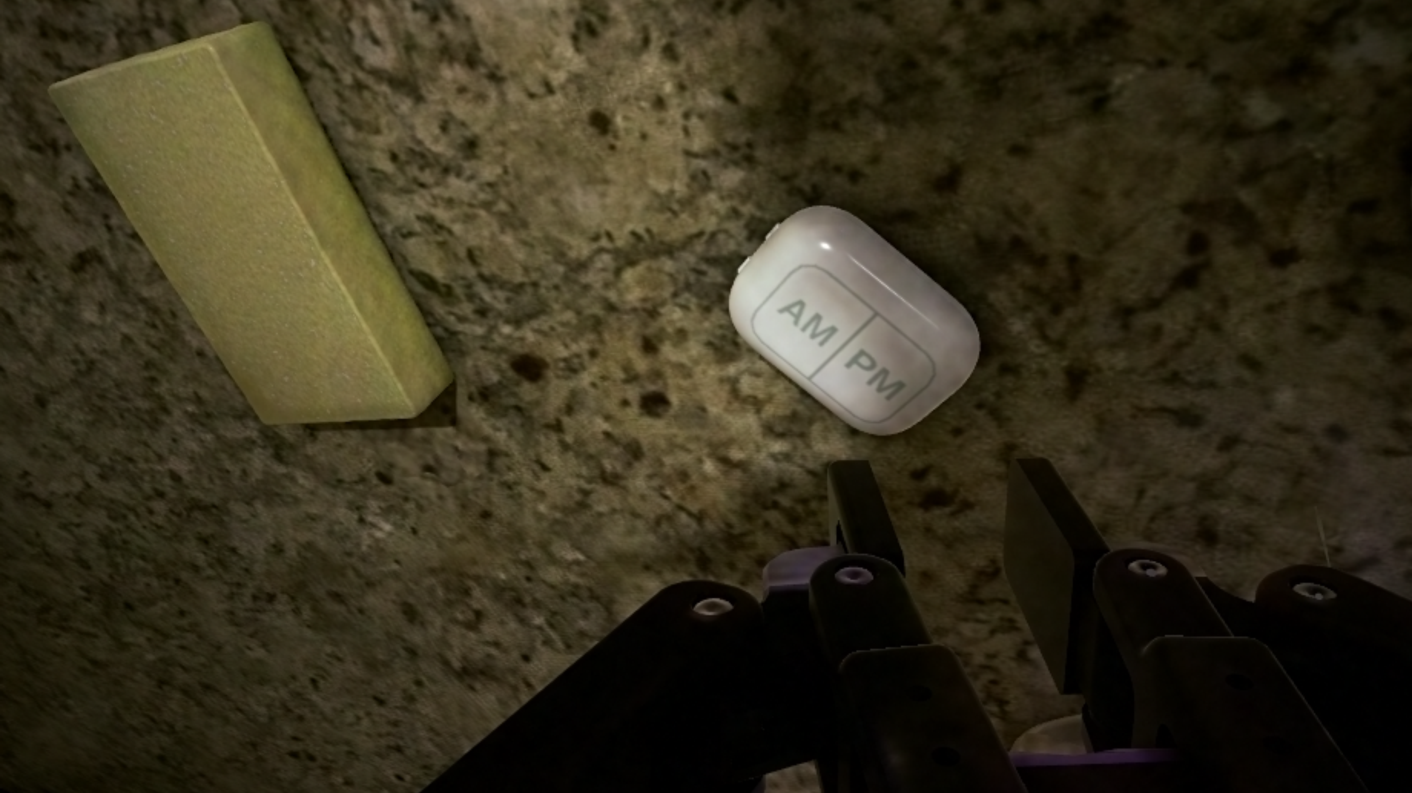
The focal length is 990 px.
Looking at the picture, what's the actual width of the small white case in m? A rough figure will do. Return JSON. Answer: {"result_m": 0.06}
Along whichever side is longest, how long is the yellow sponge in m? A rough figure will do. Return JSON. Answer: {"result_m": 0.12}
Distance of the small white case from the lens in m? A rough figure will do. Return JSON. Answer: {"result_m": 0.23}
how far is the yellow sponge @ (246,171) from the small white case @ (843,290) in real life
In m, please. A rough figure will do. Return JSON. Answer: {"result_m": 0.16}
